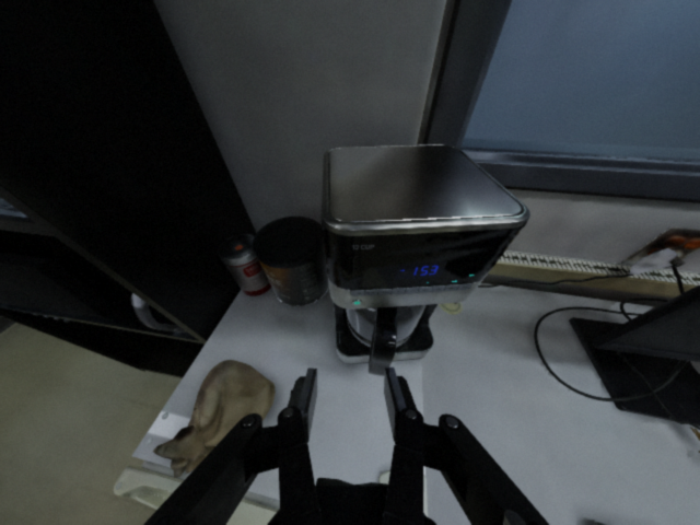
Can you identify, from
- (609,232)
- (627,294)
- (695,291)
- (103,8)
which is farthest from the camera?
(627,294)

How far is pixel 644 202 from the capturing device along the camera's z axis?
19.53 inches

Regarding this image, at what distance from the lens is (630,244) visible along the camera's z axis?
0.576 metres

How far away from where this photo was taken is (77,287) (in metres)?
0.617

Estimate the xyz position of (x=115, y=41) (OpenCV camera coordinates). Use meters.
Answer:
(-0.312, -0.295, 0.278)

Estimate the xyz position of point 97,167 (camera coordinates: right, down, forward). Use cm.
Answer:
(-33.3, -12.5, 27.6)

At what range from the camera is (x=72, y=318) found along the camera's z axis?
65.7 cm

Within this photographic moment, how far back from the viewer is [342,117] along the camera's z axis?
0.391m

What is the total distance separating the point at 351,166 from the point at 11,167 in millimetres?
351

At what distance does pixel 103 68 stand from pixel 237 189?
29.3 cm

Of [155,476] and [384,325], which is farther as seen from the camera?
[155,476]

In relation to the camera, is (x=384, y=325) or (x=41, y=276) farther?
(x=41, y=276)

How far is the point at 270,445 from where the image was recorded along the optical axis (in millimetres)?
101

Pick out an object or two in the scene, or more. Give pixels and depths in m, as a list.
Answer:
- coffee canister [311,283]: 0.488 m

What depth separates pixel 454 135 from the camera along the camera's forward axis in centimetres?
45.8

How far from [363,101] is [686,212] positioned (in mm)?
802

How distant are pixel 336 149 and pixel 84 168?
0.321m

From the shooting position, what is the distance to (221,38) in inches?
13.49
